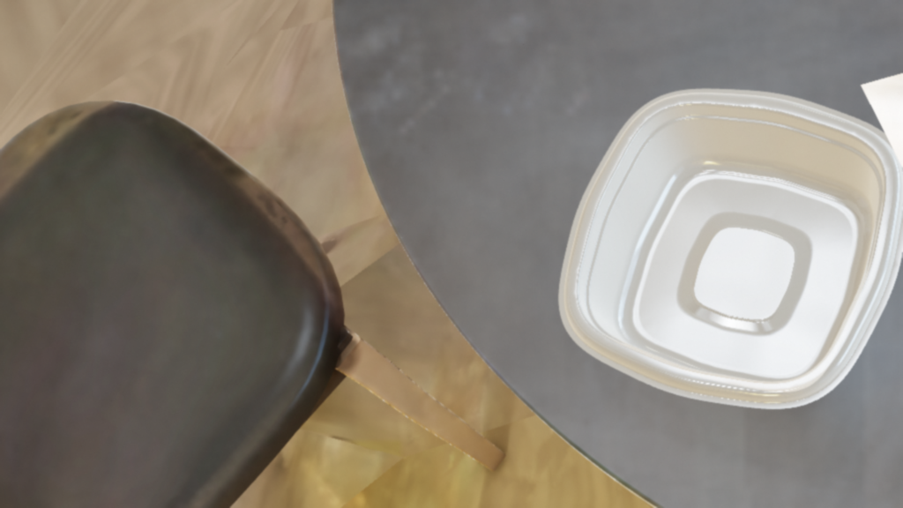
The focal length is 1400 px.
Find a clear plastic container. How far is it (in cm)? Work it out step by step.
Position in the image: (697, 227)
Edge pixels: (578, 206), (894, 285)
Size in the image = sqrt((894 - 578)^2 + (285 - 206)^2) = 326 px
Actual size: about 17.7 cm
Distance = focal length * actual size / size in the image = 1400 * 17.7 / 326 = 76.0 cm
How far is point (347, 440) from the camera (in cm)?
169.2
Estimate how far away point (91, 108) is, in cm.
142.9
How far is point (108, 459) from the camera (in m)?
1.230
